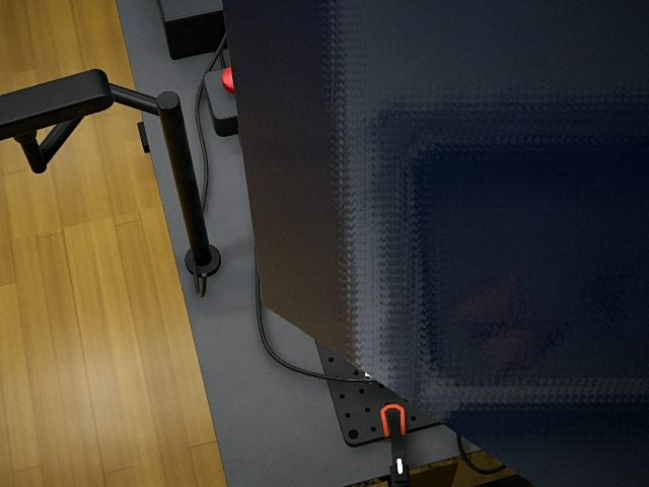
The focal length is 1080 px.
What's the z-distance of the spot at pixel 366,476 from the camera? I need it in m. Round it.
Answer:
Roughly 1.3 meters.
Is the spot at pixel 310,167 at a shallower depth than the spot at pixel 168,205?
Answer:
yes
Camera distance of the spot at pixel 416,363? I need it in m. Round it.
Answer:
Approximately 0.6 meters.
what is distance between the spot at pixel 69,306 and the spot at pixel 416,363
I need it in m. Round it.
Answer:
1.8 meters
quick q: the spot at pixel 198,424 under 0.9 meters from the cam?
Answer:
no
